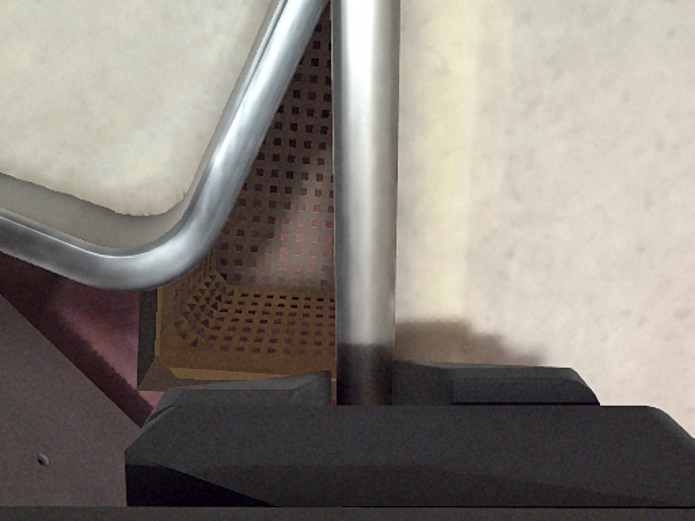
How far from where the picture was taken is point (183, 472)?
0.235ft

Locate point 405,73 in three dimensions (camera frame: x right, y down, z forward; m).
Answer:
(0.013, -0.041, 0.136)

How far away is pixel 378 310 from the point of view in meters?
0.140

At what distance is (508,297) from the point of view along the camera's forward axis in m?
0.159

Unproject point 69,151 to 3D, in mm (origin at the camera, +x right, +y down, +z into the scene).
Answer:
(-101, -40, 229)

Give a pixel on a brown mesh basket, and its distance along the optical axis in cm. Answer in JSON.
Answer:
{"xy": [181, 364], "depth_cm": 44.8}

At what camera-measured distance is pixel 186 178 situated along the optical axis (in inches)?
9.09

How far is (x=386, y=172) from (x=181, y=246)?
0.105 metres

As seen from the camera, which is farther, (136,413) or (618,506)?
(136,413)

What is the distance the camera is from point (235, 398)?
84 mm

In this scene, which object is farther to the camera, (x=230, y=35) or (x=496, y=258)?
(x=230, y=35)

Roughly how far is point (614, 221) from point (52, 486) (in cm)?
35.7

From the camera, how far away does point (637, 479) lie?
0.067 m

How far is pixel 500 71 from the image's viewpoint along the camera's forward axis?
141 millimetres

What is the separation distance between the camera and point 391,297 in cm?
14.0

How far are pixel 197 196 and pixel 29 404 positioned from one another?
277 mm

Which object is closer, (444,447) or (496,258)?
(444,447)

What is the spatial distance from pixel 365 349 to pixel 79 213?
5.34 inches
